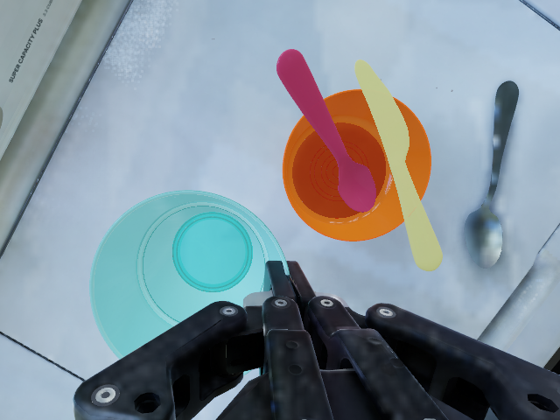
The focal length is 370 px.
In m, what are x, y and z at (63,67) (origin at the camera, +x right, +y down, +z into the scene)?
(-0.195, -0.122, 0.311)

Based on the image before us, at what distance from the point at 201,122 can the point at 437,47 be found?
0.219m

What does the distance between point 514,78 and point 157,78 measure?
0.318 m

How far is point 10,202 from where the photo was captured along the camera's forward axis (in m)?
0.307

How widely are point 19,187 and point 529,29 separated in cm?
47.6

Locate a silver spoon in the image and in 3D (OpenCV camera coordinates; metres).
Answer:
(484, 247), at (0.180, 0.040, 0.374)

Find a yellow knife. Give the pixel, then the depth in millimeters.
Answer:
[377,96], 311 millimeters

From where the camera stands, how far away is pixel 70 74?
31.3cm

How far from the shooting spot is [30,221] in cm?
31.3

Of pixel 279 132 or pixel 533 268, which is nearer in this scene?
pixel 279 132

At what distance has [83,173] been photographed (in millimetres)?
321

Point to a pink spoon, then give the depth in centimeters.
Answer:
(298, 76), 28.5 centimeters

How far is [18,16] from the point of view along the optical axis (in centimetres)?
25.7

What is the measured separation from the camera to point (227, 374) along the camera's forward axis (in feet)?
0.378

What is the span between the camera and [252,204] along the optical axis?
0.349 metres

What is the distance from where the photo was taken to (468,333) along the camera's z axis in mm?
385

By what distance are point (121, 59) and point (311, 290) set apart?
0.957 feet

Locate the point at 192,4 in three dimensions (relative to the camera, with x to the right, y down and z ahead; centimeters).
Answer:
(-8.4, -17.5, 33.4)
